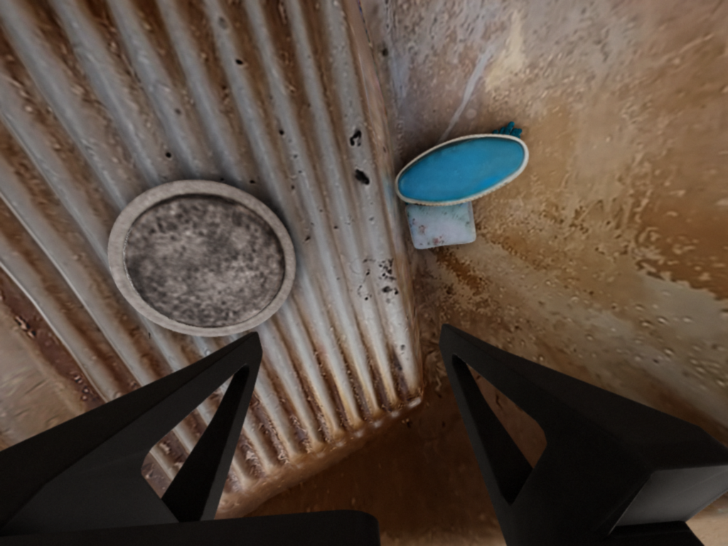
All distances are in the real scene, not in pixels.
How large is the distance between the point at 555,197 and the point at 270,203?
292 millimetres

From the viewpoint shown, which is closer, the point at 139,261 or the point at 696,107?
the point at 139,261

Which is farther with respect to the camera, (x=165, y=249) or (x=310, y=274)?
(x=310, y=274)

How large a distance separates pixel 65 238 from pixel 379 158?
198mm

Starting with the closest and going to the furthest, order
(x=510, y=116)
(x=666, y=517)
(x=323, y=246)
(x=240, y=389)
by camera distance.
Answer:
(x=666, y=517), (x=240, y=389), (x=323, y=246), (x=510, y=116)

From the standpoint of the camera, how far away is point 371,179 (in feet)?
0.557

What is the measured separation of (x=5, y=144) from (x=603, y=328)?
436mm

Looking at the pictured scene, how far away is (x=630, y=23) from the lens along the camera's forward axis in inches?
6.86

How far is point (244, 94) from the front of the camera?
13.5cm

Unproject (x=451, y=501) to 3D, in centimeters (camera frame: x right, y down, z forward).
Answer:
(7.1, 18.6, 18.7)

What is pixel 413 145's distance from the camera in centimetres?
27.8

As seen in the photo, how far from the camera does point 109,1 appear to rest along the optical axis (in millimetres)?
109

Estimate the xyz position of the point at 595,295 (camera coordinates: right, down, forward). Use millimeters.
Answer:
(234, 23, 233)

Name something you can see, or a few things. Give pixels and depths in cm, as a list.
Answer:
- blue oval scrubbing brush (436, 170): 24.2 cm

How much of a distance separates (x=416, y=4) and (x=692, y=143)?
24.8cm

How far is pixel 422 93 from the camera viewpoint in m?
0.247

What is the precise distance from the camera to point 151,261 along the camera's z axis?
0.126m

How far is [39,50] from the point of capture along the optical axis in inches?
4.18
